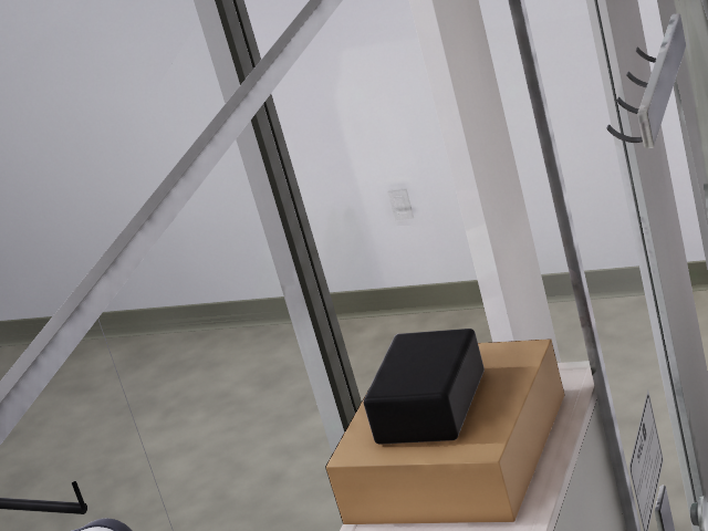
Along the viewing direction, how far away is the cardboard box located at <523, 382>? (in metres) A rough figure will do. 2.5
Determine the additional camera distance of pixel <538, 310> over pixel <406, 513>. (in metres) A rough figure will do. 0.8
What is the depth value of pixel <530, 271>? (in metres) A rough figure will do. 3.2
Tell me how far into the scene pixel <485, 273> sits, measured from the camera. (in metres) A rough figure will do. 3.1
